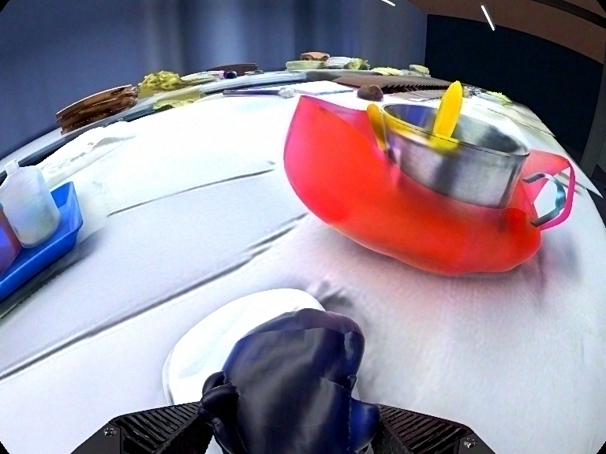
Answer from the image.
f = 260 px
Input: In the wrist image, what vertical offset does the red bag located at (317, 157) have from the end effector's pointing axis?
Output: 0.152 m up
Input: My hand camera: how far up or down to the blue tray located at (37, 261) from my aim?
Output: 0.059 m up
Input: Should the gripper go up or down in the onboard camera view so it's aimed squarely at the white bottle located at (38, 217)?
Output: up
